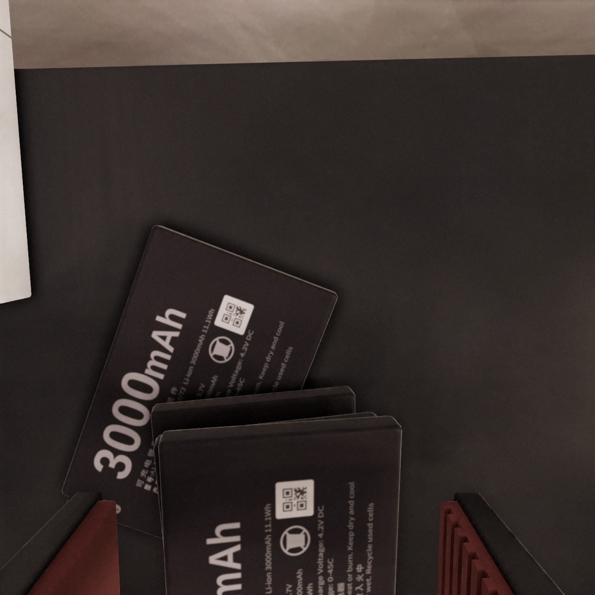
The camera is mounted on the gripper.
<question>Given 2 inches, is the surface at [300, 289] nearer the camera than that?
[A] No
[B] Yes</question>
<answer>A</answer>
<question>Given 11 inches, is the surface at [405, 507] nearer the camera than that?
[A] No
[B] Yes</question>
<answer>B</answer>
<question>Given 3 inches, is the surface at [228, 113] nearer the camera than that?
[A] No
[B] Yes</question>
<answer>A</answer>
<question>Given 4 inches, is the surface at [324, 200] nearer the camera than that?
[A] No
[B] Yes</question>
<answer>A</answer>
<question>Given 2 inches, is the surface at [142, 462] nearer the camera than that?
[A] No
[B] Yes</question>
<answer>A</answer>
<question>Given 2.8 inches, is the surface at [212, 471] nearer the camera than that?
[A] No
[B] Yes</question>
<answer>A</answer>
